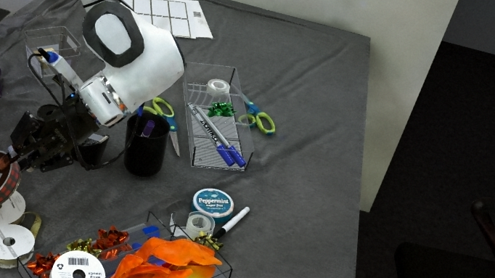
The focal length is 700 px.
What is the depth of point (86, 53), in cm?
170.0
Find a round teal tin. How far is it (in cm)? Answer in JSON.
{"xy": [205, 199], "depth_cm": 131.3}
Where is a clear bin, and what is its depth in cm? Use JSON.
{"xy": [66, 44], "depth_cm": 160.0}
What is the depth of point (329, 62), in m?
1.884
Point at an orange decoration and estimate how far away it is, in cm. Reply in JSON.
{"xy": [190, 273], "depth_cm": 99.1}
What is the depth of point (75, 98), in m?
1.150
